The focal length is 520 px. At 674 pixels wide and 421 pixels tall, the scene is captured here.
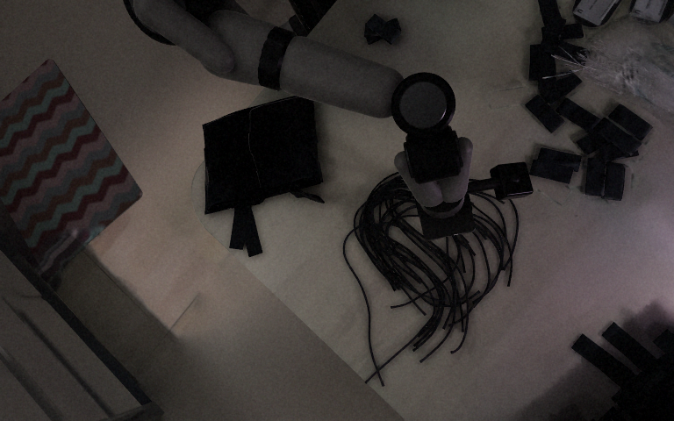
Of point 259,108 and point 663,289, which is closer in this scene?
point 663,289

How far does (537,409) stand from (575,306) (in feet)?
0.496

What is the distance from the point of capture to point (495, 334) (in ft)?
2.434

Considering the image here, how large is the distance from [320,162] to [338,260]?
16.1cm

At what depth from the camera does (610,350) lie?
2.314 feet

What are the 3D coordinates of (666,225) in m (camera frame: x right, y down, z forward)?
(0.454, 0.021, 0.713)

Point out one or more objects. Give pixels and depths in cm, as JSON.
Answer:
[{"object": "black bag", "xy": [283, 150], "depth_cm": 81.9}]

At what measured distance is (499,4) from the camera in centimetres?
81.5

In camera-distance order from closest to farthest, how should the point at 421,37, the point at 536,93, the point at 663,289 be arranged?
the point at 663,289, the point at 536,93, the point at 421,37

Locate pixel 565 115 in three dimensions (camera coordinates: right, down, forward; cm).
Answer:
(33.6, -14.0, 76.0)

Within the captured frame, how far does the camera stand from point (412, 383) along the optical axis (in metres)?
0.757

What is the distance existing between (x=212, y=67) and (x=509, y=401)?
1.925ft

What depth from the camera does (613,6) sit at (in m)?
0.770

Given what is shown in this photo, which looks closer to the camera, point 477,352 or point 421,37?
point 477,352

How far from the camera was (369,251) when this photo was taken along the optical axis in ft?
2.622

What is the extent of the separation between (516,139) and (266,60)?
0.427m

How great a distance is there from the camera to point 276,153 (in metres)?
0.820

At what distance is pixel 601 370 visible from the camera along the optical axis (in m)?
0.700
